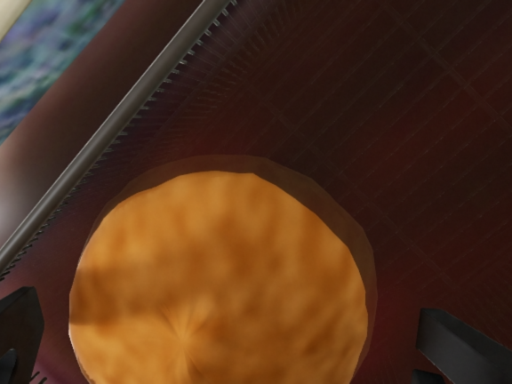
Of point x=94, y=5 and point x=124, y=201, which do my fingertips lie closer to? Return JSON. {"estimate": "point x=124, y=201"}
